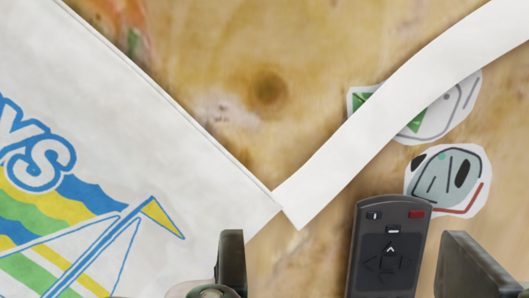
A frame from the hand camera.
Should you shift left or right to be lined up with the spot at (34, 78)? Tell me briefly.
Going by the photo, left.
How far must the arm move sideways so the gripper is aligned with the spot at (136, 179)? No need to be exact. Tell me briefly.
From here, 8 cm to the left.
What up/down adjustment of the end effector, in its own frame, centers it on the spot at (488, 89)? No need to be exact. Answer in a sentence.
Shift 3 cm up.
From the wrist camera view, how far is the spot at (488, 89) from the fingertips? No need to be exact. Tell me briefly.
Around 16 cm, I'd say.
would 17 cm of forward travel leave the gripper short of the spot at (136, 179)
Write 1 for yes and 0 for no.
0
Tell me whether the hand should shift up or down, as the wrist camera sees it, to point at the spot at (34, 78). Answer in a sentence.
Go up.
